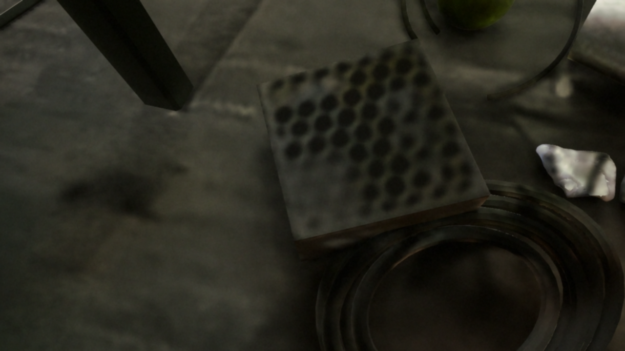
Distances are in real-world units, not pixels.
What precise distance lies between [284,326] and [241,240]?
0.08 m

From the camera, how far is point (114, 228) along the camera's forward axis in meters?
0.40

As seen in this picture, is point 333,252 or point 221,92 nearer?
point 333,252

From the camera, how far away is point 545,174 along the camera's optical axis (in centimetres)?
37.8

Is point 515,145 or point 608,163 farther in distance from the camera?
point 515,145

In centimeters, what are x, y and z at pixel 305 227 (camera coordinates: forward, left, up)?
(31.0, 0.5, -3.5)

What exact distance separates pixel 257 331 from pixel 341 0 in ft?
1.05

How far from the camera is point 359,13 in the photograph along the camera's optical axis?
45.7 centimetres

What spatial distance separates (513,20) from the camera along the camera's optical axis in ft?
1.43

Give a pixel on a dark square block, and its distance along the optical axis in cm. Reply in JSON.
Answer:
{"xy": [378, 115], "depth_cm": 33.7}

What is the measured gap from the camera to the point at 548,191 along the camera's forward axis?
1.221 ft

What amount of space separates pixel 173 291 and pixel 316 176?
153 mm

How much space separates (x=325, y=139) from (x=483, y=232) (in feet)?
0.43

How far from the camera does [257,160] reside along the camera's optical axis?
0.41 m

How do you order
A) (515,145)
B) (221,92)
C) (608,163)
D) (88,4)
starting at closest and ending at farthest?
(88,4) < (608,163) < (515,145) < (221,92)

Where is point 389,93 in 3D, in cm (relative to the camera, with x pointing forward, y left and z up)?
(34.2, -5.7, 6.0)

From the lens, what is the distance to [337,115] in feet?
1.11

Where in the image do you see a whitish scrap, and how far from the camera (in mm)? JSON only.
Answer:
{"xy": [581, 181], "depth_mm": 350}

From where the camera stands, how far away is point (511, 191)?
0.36 metres
